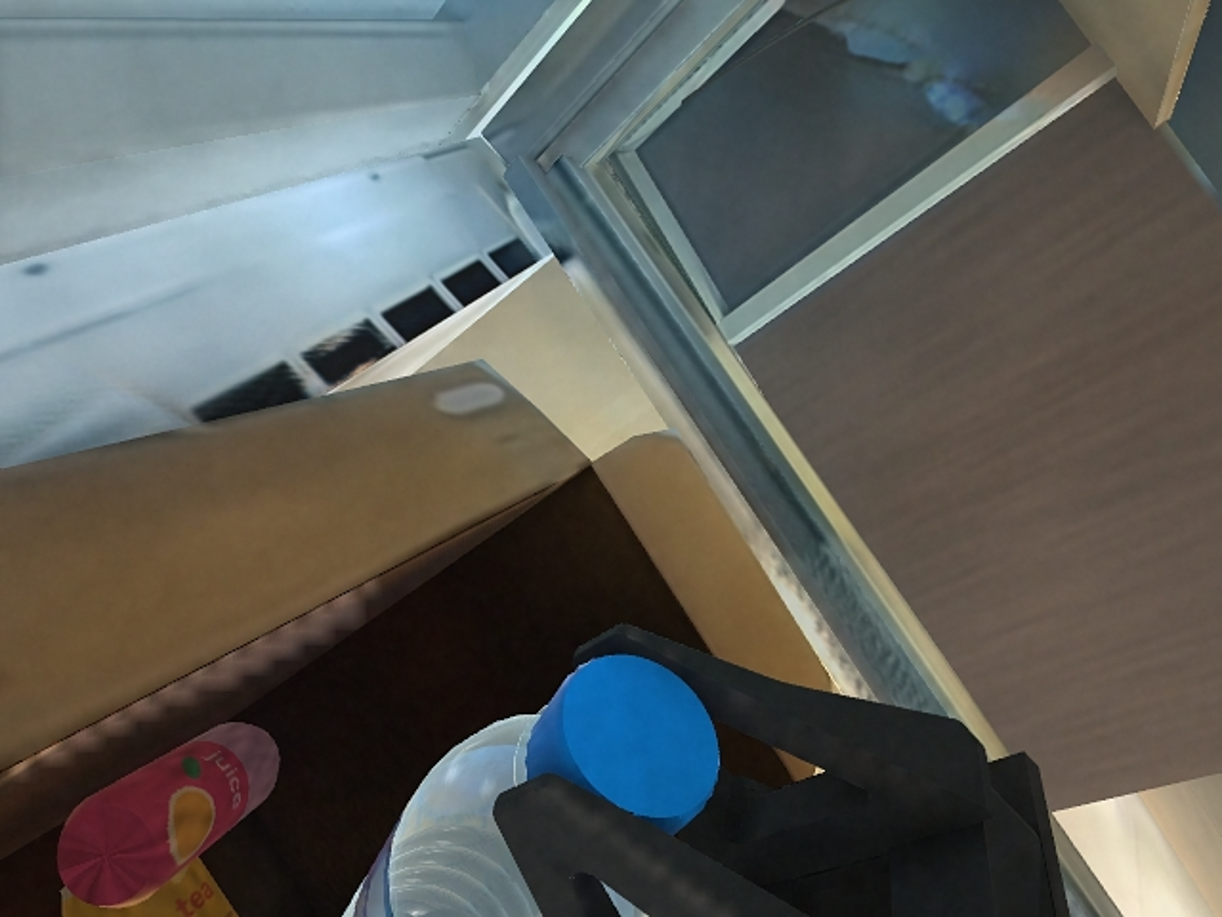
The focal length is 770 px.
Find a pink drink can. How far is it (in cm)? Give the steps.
Location: (178, 809)
Opposite edges: (68, 889), (260, 727)
Size in the image = √((260 − 68)² + (889 − 727)²) = 251 px
Actual size ≈ 12.4 cm
Depth = focal length × actual size ÷ size in the image = 770 × 12.4 ÷ 251 = 38.0 cm
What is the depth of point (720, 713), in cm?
14.3
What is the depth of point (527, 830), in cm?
11.9
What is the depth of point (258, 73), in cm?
28.0
